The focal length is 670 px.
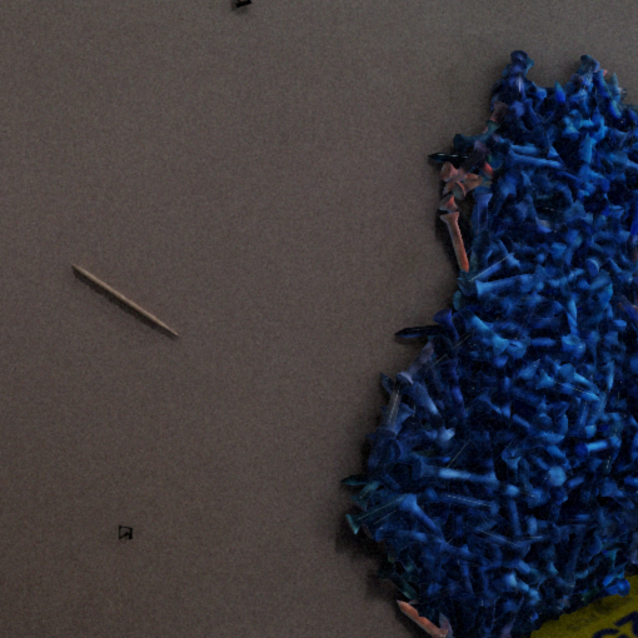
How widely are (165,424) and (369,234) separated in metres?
0.095

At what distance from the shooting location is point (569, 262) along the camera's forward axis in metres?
0.240

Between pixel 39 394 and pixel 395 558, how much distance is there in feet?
0.432

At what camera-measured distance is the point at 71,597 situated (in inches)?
8.08

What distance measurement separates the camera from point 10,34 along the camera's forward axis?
0.206 meters

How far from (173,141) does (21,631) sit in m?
0.181

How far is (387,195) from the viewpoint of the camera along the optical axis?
0.233 meters

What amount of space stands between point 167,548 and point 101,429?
47 mm

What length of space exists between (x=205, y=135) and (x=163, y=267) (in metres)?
0.048

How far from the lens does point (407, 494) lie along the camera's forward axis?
0.222 metres

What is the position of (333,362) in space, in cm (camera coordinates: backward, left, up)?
(-22.7, -0.5, -1.5)

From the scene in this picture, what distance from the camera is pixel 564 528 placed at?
230mm

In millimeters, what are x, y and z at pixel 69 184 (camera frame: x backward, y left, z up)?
(-210, 83, 46)

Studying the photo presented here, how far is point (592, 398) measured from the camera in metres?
0.217

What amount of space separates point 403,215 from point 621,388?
4.30 inches

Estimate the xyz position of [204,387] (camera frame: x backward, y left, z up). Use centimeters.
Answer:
(-21.7, 3.8, -2.3)

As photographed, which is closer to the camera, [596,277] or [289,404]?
[289,404]

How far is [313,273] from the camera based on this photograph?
0.743 feet

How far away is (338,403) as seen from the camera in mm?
227
